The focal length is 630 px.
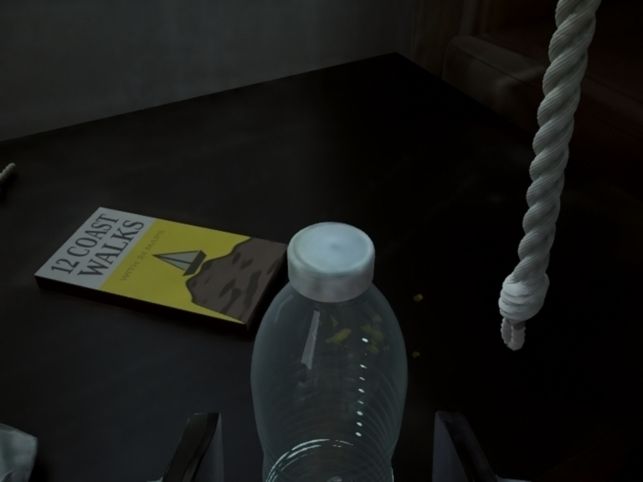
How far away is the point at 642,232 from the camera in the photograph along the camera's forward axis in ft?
1.778

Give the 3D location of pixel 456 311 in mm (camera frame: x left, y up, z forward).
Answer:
(-100, -52, 467)

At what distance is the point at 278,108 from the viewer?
718mm

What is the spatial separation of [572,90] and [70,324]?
1.249 feet

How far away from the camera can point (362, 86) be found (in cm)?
76.2

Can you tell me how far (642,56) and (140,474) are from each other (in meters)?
0.800

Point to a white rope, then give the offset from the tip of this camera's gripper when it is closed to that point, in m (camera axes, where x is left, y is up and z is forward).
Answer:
(552,147), offset (-0.078, 0.083, 0.058)

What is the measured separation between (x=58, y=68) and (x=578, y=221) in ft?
2.802

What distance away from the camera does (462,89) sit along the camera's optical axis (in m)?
0.905

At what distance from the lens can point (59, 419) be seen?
394 millimetres

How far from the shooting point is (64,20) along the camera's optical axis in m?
0.996

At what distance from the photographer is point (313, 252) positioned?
209 mm

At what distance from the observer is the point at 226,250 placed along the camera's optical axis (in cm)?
50.0

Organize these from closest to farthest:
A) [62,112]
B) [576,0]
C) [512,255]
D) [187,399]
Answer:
1. [576,0]
2. [187,399]
3. [512,255]
4. [62,112]

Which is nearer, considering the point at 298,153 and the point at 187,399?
the point at 187,399

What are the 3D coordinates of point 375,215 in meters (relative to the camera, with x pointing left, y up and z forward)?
(-0.048, 0.023, 0.560)

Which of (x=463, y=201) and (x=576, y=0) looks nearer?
(x=576, y=0)

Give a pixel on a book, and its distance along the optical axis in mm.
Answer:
[114,241], 508 mm

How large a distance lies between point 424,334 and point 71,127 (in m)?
0.457
